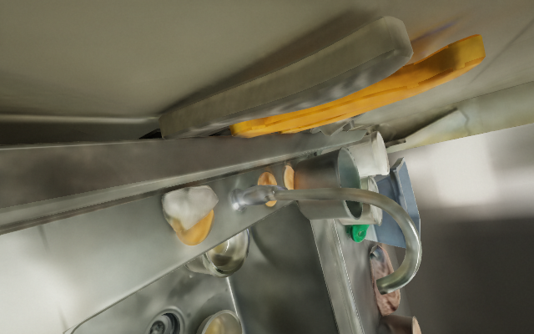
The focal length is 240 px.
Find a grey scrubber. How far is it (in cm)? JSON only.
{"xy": [188, 204], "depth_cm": 30.5}
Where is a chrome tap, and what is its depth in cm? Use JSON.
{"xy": [242, 198], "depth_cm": 40.5}
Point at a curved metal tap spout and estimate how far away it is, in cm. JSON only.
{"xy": [412, 245], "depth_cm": 27.5}
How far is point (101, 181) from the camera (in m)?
0.123
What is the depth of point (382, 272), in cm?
87.0
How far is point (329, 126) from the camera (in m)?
0.284
